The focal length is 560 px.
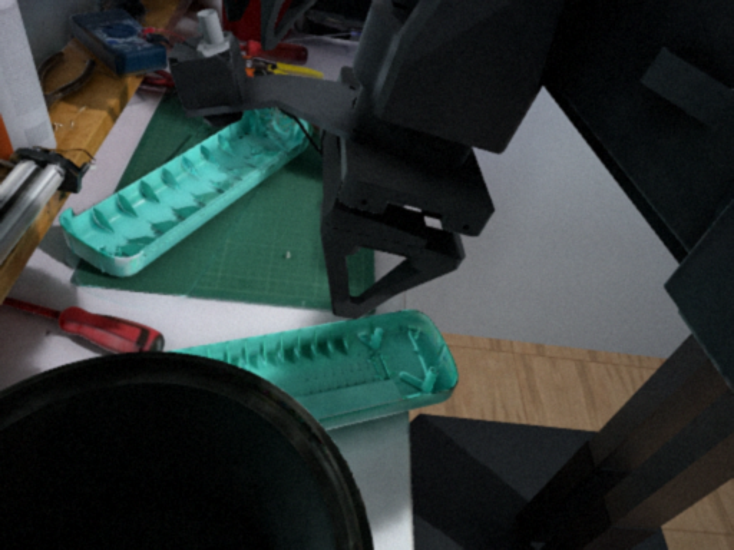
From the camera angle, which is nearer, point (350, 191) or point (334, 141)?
point (350, 191)

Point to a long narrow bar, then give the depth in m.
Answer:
(25, 179), 0.499 m

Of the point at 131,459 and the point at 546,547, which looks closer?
the point at 131,459

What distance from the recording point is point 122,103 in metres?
0.679

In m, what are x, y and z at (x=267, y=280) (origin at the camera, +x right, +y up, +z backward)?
(-0.105, -0.005, -0.584)

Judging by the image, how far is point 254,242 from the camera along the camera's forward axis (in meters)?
0.619

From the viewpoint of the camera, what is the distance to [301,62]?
35.86 inches

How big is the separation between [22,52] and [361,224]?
42.3cm

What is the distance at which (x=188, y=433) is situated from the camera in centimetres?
30.5

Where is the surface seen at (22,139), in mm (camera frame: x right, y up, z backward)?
(-324, 127, -521)

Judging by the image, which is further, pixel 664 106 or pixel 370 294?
pixel 370 294

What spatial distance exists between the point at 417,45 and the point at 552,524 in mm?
1139

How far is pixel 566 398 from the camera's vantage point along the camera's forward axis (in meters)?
1.765

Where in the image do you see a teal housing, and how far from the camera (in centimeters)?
(139, 222), 60.7 centimeters

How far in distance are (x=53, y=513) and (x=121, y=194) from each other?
0.390 m

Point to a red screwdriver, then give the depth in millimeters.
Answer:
(122, 337), 476 millimeters

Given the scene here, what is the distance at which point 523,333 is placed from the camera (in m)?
1.867

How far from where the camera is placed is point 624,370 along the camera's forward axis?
6.190 ft

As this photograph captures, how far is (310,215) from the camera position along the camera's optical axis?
0.666m

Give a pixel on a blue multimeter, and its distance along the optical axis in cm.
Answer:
(103,40), 68.2 cm

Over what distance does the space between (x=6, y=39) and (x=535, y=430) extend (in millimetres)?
1291
